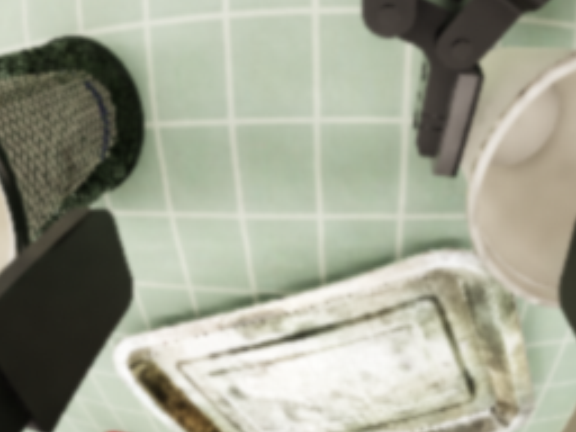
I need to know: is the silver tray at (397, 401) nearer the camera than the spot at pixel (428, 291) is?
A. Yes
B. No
B.
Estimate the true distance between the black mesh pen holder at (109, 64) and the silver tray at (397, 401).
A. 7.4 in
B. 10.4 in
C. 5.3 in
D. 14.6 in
B.
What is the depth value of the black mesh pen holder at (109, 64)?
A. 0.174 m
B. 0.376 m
A.
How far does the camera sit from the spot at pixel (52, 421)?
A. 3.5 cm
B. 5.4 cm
B.
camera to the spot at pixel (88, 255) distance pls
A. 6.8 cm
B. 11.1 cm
A.
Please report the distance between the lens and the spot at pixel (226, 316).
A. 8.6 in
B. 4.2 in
A.
